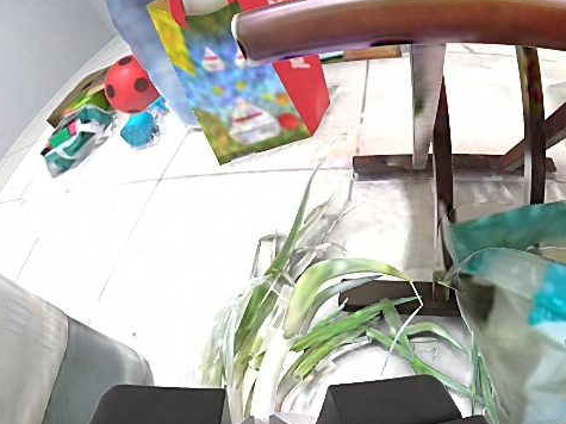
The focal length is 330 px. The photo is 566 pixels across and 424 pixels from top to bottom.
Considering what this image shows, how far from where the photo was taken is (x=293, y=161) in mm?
567

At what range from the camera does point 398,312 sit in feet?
1.132

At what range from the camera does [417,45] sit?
5.32 inches

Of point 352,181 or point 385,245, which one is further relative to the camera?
point 352,181

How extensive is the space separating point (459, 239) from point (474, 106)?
37.1 centimetres

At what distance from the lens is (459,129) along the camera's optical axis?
50.2 centimetres

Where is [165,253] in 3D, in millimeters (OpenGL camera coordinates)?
(-198, -67, -529)

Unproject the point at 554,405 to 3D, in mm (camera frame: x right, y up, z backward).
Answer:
(214, -134, -161)

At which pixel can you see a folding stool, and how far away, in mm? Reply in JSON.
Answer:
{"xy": [416, 18], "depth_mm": 122}

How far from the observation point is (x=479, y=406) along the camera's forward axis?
0.259m

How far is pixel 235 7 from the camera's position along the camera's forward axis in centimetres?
43.3

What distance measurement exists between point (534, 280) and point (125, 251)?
0.608 m

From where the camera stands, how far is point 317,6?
0.429ft

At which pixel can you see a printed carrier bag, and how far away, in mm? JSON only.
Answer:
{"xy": [252, 110], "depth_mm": 553}

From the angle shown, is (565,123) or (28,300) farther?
(28,300)

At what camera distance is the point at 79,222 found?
2.276 ft

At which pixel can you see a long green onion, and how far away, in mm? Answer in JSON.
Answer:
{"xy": [305, 312], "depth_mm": 148}

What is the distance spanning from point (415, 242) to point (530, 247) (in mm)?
156

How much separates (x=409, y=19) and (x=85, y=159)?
3.386ft

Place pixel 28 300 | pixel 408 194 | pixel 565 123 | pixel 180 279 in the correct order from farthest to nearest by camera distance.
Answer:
1. pixel 180 279
2. pixel 408 194
3. pixel 28 300
4. pixel 565 123
